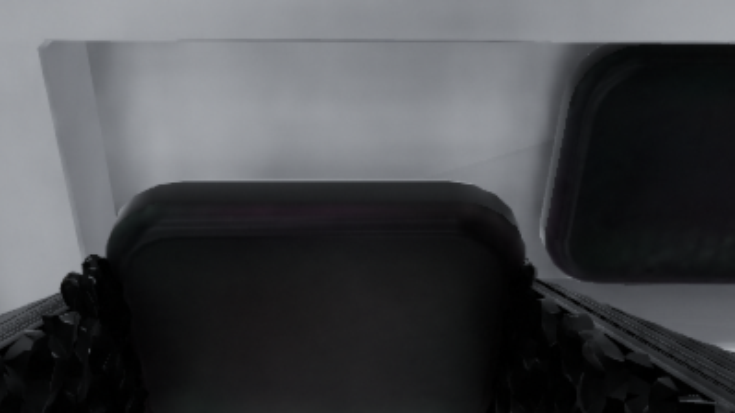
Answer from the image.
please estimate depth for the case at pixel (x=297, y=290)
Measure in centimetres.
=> The camera is 8.4 cm from the case at pixel (x=297, y=290).
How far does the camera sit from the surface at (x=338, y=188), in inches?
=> Roughly 3.2 in from the viewpoint.
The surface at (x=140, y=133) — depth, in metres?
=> 0.115 m, roughly.
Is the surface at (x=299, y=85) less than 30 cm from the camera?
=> yes
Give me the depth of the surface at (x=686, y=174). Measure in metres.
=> Roughly 0.112 m.
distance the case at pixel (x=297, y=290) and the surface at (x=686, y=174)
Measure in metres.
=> About 0.061 m apart.
